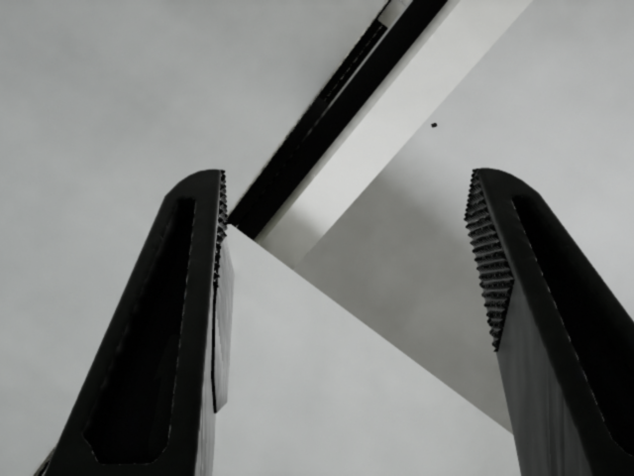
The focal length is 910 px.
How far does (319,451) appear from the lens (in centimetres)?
28.7

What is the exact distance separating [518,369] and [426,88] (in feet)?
0.724

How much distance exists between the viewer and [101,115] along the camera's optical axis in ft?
1.067

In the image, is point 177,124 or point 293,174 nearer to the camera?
point 177,124

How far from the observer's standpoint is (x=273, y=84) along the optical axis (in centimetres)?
39.2

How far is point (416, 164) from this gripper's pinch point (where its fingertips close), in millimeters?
354

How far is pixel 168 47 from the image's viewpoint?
1.211 ft

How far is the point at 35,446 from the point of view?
23.9 cm

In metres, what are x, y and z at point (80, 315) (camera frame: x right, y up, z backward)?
(-0.071, -0.023, -0.270)

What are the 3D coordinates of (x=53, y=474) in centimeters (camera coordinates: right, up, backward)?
(-2.4, -2.2, -8.3)

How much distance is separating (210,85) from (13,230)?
0.121 metres

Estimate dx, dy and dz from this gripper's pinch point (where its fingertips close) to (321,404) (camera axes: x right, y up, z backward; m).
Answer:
(-0.003, -0.061, -0.166)

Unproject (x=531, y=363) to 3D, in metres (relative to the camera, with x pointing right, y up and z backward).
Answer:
(0.025, -0.014, -0.105)

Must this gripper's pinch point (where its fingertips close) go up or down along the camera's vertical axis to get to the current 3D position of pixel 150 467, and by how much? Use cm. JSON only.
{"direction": "down", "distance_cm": 2.7}

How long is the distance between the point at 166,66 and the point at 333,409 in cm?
15.3

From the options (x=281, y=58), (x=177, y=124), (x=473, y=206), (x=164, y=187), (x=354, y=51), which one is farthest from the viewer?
(x=354, y=51)

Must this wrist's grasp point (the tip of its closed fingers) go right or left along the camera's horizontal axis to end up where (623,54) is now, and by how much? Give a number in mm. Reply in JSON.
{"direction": "right", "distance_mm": 134}

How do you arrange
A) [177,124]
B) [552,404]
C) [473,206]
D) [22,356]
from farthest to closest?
[177,124], [22,356], [473,206], [552,404]

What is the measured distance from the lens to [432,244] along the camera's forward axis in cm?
50.9

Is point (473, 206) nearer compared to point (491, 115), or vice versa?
point (473, 206)

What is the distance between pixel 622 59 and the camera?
1.361 feet

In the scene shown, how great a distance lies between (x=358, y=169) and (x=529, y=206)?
0.740 feet

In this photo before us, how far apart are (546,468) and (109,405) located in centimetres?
4.8

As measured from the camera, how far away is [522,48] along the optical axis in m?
0.427

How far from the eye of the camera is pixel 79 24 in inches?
13.72

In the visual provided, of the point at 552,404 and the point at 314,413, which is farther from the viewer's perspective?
the point at 314,413
